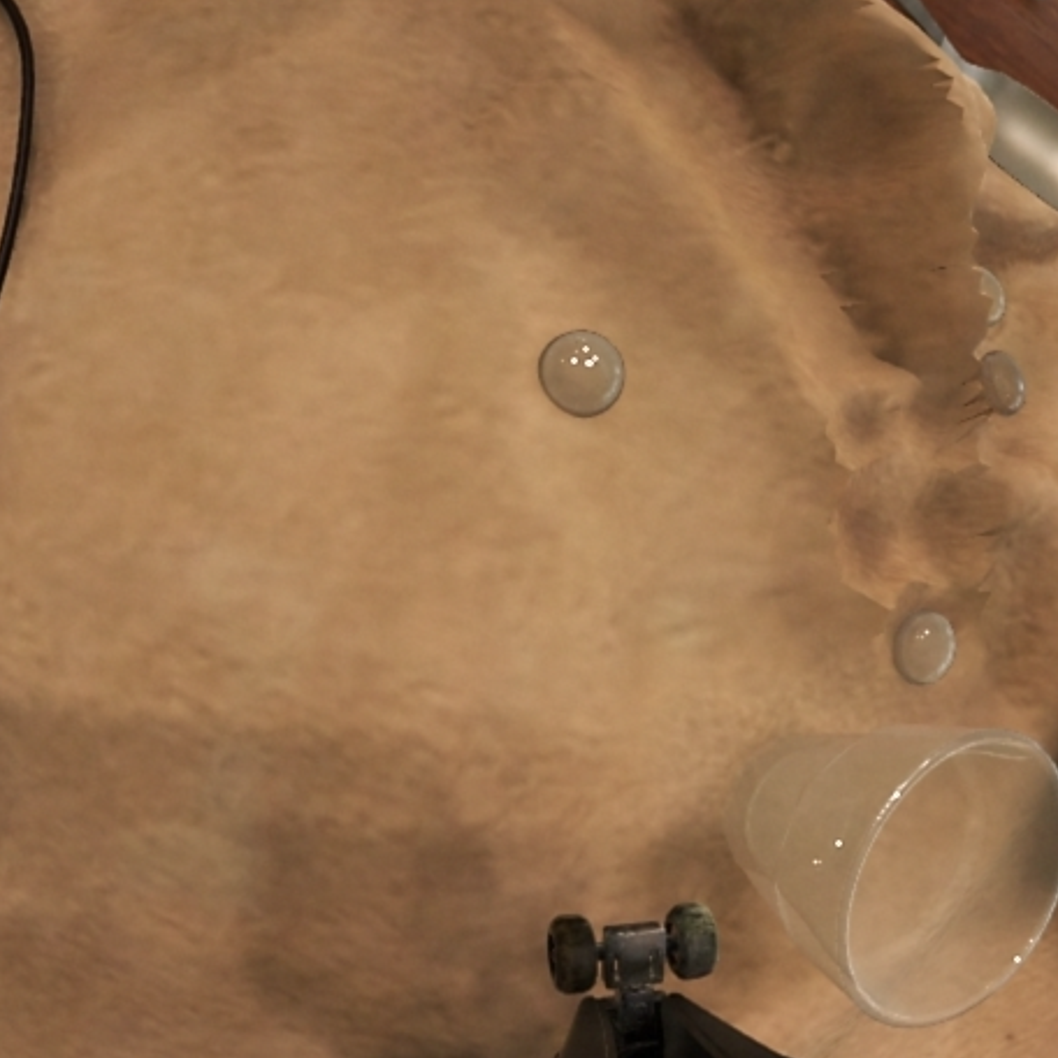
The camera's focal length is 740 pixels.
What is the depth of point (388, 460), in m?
0.142
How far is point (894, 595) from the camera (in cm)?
15.0
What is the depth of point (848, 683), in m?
0.154
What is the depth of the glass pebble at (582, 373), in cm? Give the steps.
Physical size ≈ 1.7 cm
Edge pixels: (550, 341), (612, 403)
Size in the image = √((612 − 550)² + (403 − 341)²) = 88 px
Distance = focal length × physical size ÷ size in the image = 740 × 1.7 ÷ 88 = 14.3 cm
